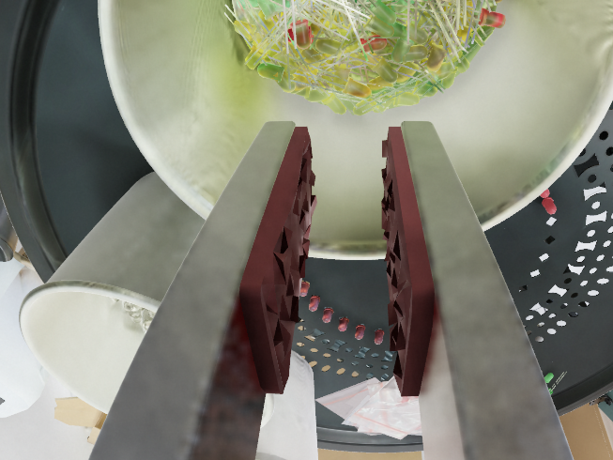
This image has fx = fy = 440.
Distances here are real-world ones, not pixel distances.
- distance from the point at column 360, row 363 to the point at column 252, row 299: 26.4 centimeters
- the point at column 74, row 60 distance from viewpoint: 16.8 centimeters
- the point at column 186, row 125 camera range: 10.2 centimeters
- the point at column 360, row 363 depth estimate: 28.6 centimeters
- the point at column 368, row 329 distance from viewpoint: 26.0 centimeters
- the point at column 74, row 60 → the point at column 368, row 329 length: 21.7 centimeters
